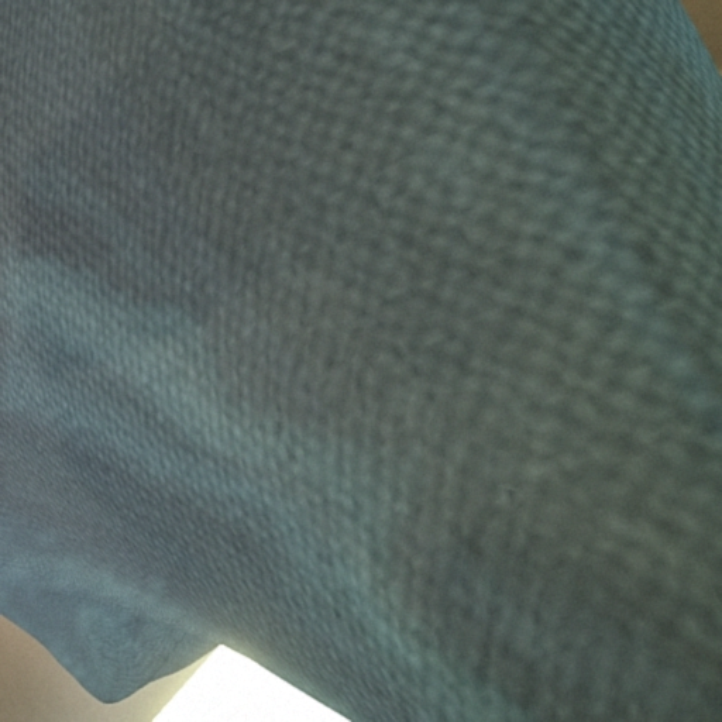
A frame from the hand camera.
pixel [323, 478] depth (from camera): 5 cm.
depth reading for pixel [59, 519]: 10 cm.
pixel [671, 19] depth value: 7 cm.
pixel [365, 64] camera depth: 6 cm.
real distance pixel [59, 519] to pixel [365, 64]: 7 cm.
